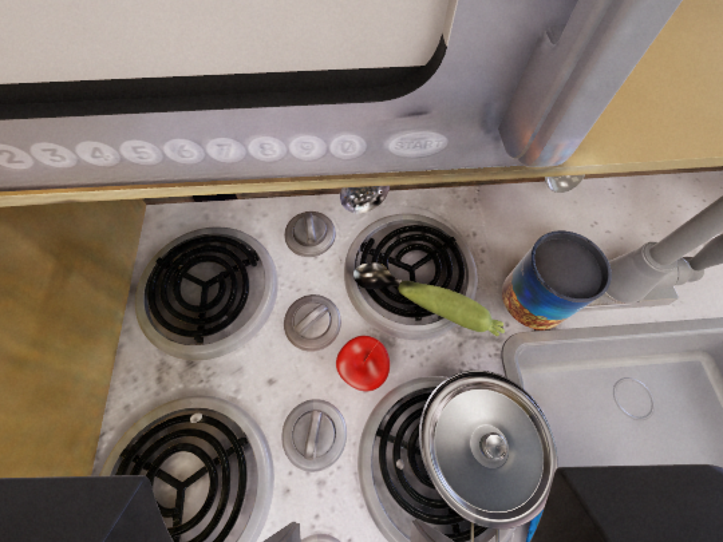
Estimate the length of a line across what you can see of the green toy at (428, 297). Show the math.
Real span ~ 14.1 cm
Edges: (356, 269), (502, 326)
Apparent span = sqrt((502 - 356)**2 + (326 - 269)**2) = 157 px
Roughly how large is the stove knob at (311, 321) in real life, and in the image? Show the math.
Real span ~ 3.4 cm
Edges: (311, 302), (311, 339)
Apparent span = 339 - 302 = 37 px
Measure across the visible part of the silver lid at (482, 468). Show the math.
Real span ~ 9.6 cm
Edges: (465, 519), (511, 385)
Apparent span = sqrt((511 - 465)**2 + (519 - 385)**2) = 142 px
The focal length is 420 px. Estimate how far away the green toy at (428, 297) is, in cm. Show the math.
Depth = focal length * real span / apparent span = 420 * 14.1 / 157 = 37.7 cm
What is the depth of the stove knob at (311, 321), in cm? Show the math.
Depth = focal length * real span / apparent span = 420 * 3.4 / 37 = 38.6 cm
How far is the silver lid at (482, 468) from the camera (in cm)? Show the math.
Depth = focal length * real span / apparent span = 420 * 9.6 / 142 = 28.4 cm
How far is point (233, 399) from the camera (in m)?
0.36
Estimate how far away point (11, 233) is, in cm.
26.6
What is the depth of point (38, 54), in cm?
13.1
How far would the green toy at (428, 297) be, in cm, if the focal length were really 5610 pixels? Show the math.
Depth = focal length * real span / apparent span = 5610 * 14.1 / 157 = 503.8 cm
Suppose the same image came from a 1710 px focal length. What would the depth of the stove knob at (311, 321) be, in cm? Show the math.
Depth = focal length * real span / apparent span = 1710 * 3.4 / 37 = 157.1 cm
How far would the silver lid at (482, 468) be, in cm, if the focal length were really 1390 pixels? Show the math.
Depth = focal length * real span / apparent span = 1390 * 9.6 / 142 = 94.0 cm
